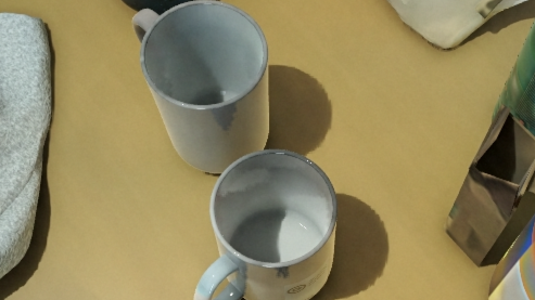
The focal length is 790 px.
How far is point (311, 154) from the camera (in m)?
0.664
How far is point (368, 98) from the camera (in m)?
0.686
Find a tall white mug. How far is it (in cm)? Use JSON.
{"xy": [200, 80], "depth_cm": 64.8}
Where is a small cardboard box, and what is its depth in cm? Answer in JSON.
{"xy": [475, 206], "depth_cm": 56.5}
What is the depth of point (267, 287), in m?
0.554
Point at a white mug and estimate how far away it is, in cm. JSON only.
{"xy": [265, 218], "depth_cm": 63.3}
